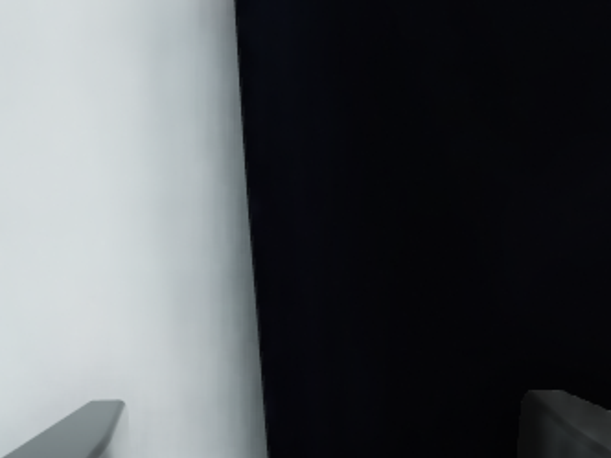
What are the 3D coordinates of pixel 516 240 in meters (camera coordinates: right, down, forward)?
(0.027, 0.001, 0.125)

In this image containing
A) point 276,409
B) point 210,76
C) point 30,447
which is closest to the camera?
point 30,447

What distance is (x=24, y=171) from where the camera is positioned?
0.127 metres

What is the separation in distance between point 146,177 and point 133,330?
0.021 meters

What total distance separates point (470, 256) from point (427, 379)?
1.7 centimetres

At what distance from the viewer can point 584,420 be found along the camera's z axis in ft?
0.316

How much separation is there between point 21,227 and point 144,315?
0.020 meters

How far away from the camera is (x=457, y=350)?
121 millimetres

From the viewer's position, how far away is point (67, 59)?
0.131 metres

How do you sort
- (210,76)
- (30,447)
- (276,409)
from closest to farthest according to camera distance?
1. (30,447)
2. (276,409)
3. (210,76)

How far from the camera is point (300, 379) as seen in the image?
116 mm

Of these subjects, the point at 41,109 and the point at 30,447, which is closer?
the point at 30,447

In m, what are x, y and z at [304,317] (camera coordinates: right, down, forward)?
(0.000, 0.011, 0.117)

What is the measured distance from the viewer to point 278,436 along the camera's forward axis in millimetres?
115

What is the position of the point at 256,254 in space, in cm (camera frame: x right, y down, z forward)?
(-0.6, 0.3, 11.7)

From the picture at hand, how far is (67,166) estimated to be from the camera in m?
0.128

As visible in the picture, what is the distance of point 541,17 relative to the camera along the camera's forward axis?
13.1 centimetres

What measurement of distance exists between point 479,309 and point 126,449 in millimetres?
48

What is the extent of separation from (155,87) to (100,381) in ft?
0.135

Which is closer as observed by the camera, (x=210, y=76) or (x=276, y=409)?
(x=276, y=409)

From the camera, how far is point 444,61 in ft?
0.413

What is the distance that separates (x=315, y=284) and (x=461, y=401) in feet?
0.078
